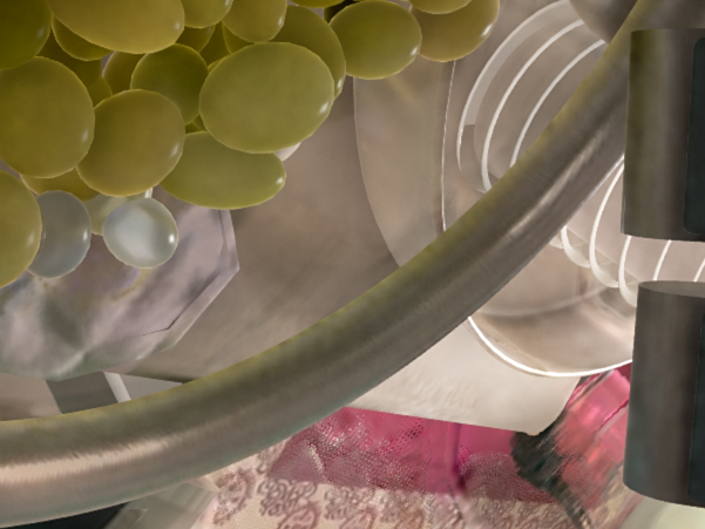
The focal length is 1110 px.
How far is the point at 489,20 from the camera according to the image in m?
0.240

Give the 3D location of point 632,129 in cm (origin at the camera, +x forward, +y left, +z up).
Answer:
(13.1, -3.3, 1.6)

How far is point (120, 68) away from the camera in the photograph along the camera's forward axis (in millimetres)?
223

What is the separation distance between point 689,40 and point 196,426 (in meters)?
0.119

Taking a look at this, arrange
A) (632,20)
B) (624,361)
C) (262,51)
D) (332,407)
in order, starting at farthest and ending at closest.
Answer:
1. (624,361)
2. (632,20)
3. (332,407)
4. (262,51)

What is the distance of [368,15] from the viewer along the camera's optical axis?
22.7 centimetres

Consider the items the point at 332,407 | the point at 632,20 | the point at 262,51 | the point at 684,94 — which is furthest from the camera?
the point at 632,20

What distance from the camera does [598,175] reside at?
0.245 metres

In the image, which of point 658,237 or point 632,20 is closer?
point 658,237

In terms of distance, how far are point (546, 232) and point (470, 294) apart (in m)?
0.022

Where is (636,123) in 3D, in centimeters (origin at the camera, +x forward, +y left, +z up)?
(13.1, -3.4, 1.7)

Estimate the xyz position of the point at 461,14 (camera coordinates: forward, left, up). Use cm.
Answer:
(23.5, -2.3, 5.3)

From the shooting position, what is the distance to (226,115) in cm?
19.9

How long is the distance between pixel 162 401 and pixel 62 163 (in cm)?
5.1

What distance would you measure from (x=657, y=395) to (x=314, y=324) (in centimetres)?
11.0

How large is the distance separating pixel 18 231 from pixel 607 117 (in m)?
0.131

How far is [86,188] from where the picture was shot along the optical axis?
0.713 ft

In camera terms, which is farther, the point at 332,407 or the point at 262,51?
the point at 332,407

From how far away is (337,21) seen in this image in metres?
0.229

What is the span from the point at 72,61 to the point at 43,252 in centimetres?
3.7

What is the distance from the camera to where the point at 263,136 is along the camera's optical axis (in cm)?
20.1

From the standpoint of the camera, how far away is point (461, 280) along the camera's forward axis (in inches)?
9.39
